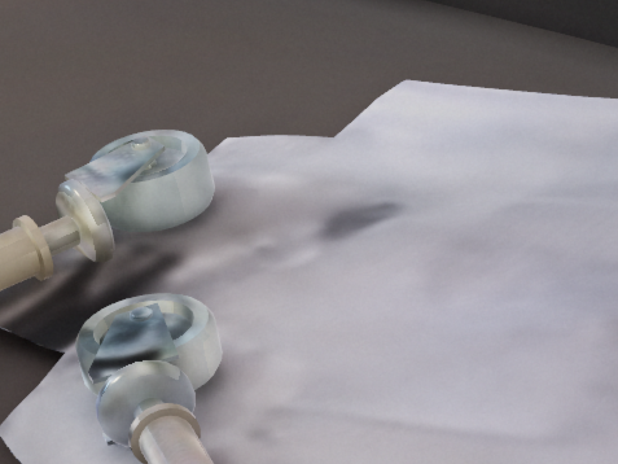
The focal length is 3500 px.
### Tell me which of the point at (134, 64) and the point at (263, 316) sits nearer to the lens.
the point at (263, 316)

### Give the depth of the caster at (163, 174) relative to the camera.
~1.075 m

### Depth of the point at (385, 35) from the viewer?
~1.248 m

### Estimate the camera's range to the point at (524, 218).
~1.053 m

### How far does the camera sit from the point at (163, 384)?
~0.963 m

